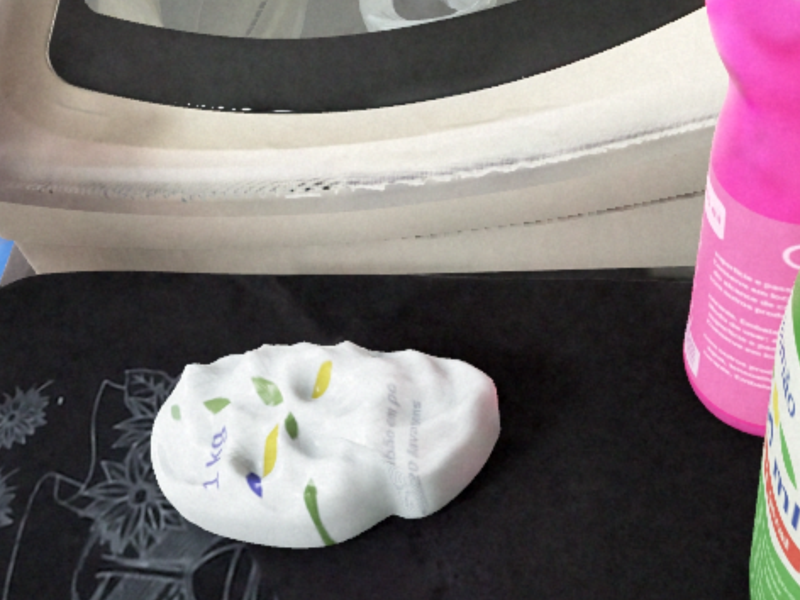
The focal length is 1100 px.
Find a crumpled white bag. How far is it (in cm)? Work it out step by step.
Location: (265, 419)
Opposite edges: (150, 450), (498, 437)
Apparent span = √((498 - 150)² + (450 - 437)²) = 348 px
Actual span ≈ 13.8 cm
Depth = focal length · actual span / apparent span = 1100 · 13.8 / 348 = 43.6 cm
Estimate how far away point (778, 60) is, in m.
0.287
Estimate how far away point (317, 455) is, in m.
0.417
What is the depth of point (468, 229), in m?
0.699
